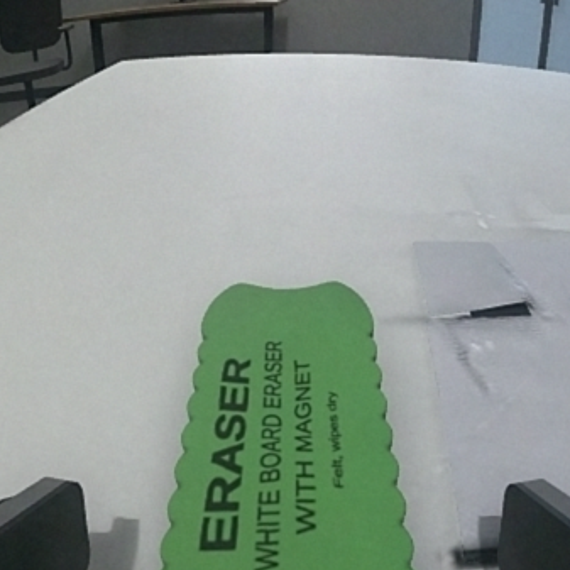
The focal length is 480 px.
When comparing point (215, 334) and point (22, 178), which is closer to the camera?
point (215, 334)

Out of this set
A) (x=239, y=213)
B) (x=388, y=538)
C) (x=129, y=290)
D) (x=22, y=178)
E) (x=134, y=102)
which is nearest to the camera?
(x=388, y=538)

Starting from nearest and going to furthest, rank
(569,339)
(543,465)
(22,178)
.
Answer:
(543,465), (569,339), (22,178)

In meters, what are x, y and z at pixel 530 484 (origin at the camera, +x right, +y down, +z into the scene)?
(0.047, 0.040, 0.080)

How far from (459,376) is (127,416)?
4.18 inches

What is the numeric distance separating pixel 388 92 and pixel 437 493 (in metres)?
0.439

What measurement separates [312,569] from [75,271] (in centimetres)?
16.7

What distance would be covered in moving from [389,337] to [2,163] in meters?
0.323

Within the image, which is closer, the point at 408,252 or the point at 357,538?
the point at 357,538

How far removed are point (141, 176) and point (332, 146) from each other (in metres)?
0.133

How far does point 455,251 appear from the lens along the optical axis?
0.692 ft

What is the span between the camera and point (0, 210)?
258mm

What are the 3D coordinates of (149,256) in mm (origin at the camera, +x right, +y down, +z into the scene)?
(-62, -12, 214)

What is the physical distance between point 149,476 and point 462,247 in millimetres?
165

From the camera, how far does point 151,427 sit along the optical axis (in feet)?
0.451

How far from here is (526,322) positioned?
0.559 ft

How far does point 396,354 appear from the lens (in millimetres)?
161

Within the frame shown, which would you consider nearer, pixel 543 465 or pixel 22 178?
pixel 543 465

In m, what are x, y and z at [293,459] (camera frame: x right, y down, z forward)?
(0.002, 0.041, 0.109)

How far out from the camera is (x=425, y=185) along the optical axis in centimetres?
27.3

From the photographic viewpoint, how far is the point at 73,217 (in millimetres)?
248

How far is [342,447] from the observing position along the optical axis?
0.111 metres

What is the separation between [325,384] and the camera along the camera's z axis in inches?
5.01
